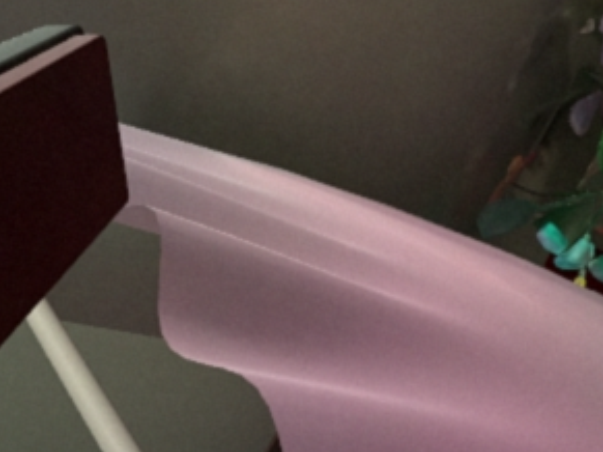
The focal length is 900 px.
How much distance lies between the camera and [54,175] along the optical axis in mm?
98

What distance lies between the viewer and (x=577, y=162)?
87.6 cm

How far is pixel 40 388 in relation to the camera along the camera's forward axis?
6.114ft

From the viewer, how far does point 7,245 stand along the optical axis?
8.9 centimetres

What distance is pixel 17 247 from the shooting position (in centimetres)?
9.1

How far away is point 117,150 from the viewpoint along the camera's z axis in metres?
0.114
